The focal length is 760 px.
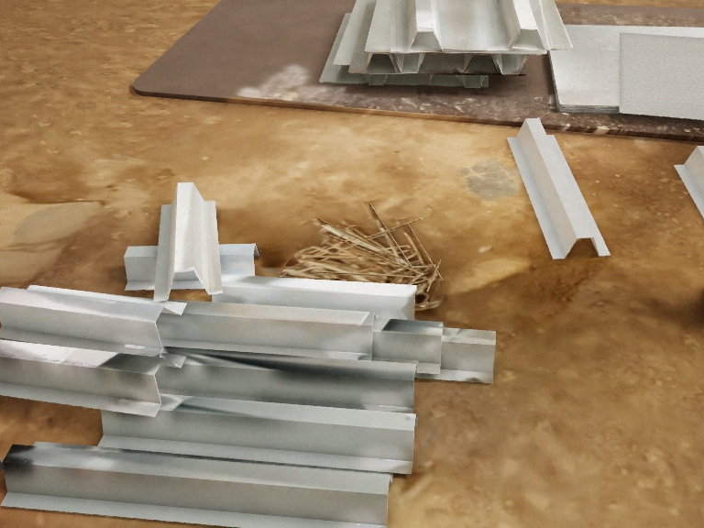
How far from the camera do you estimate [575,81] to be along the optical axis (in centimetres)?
131.3

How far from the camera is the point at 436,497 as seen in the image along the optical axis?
73.6 centimetres

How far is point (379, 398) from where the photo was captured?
2.662 ft

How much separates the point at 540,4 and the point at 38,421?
1112 mm

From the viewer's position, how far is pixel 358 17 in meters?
1.503

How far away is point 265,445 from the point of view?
0.783 metres

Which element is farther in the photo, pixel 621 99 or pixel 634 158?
pixel 621 99

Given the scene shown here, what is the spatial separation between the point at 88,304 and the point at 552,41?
87.4cm

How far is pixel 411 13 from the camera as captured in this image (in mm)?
1357

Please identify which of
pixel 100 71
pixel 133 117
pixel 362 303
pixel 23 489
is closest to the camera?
pixel 23 489

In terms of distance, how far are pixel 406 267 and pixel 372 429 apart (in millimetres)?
276

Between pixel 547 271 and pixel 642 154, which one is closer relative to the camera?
pixel 547 271

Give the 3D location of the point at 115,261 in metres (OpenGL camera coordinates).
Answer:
(-0.320, 0.003, -1.040)

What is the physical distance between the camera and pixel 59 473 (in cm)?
74.9

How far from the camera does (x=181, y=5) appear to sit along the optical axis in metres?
1.726

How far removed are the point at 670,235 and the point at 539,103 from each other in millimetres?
376

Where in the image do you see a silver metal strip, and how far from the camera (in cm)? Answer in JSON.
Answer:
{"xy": [198, 247], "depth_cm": 93.7}

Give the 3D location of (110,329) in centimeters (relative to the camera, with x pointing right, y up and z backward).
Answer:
(-26.4, -7.2, -84.1)
